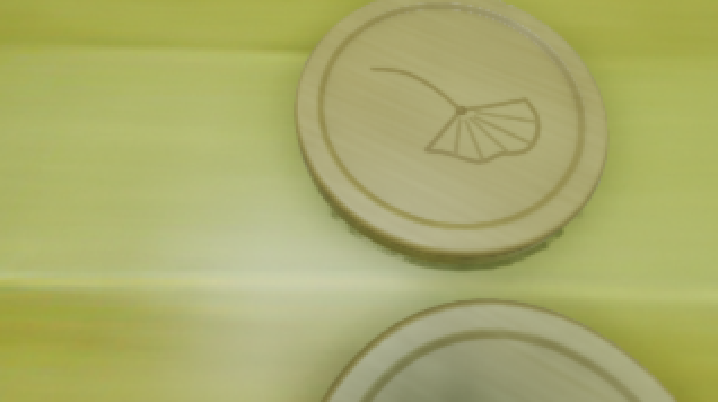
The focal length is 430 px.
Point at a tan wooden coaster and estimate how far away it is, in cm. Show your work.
Pixel: (513, 156)
Opposite edges: (295, 127), (606, 127)
Size in pixels = 606 - 295 = 311 px
Physical size ≈ 7.4 cm
Distance from the camera = focal length · physical size / size in pixels = 430 · 7.4 / 311 = 10.2 cm
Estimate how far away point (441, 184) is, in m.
0.098
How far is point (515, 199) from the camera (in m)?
0.096
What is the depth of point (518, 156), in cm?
10.1
